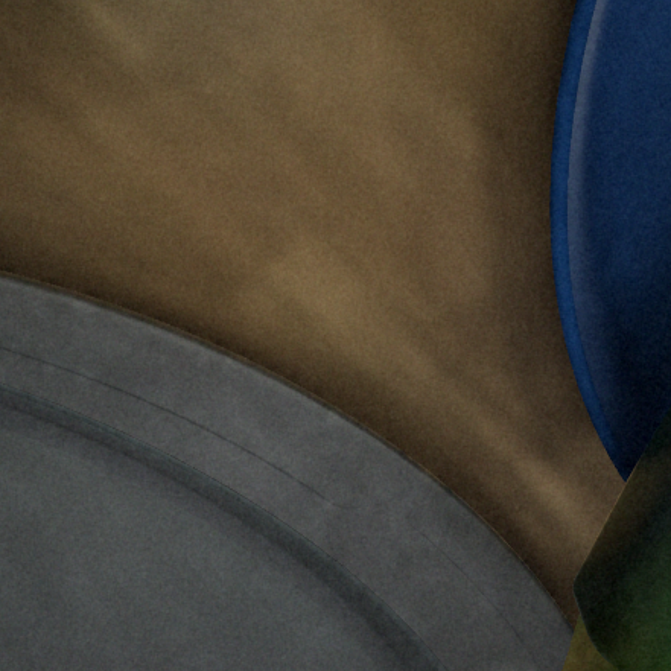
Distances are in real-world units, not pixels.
Distance (pixel <658, 37>, pixel <14, 616>): 148 mm
pixel <658, 37> depth (from camera): 120 mm
pixel <595, 92> depth: 121 mm
estimated depth of pixel <151, 607>: 170 mm
pixel <451, 522> camera depth: 147 mm
farther from viewpoint pixel <559, 297> vs pixel <639, 390>: pixel <639, 390>
